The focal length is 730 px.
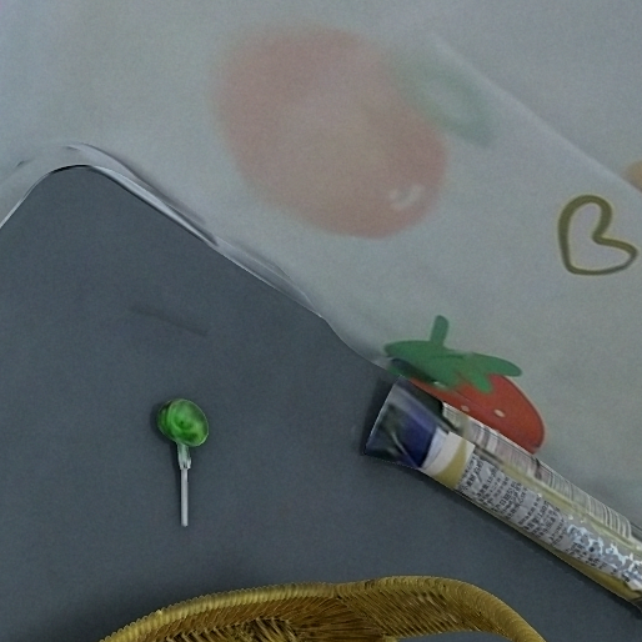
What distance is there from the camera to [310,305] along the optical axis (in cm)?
58.7

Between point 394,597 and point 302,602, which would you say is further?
point 302,602

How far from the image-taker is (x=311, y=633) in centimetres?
47.6

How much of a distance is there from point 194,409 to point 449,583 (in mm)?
214

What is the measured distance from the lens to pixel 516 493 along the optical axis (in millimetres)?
555

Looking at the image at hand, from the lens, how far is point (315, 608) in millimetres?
462

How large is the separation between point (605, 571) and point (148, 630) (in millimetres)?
372

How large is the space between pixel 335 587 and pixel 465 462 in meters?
0.165

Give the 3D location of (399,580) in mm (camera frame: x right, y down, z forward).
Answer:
(40, 132, 373)

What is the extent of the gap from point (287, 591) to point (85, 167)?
0.337 meters

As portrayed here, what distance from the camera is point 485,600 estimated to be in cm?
31.3

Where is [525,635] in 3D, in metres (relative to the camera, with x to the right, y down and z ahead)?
(0.078, 0.121, 0.282)

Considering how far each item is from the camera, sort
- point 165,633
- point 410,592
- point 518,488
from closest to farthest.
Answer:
point 410,592 < point 165,633 < point 518,488

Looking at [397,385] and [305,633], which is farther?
[397,385]

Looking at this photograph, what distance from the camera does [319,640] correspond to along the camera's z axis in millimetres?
476

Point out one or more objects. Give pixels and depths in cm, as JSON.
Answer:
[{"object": "green lollipop", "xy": [187, 419], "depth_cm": 47.9}, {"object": "wrapped biscuit roll", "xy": [516, 500], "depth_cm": 55.5}]

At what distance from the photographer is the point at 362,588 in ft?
1.306

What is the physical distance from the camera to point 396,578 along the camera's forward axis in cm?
37.6
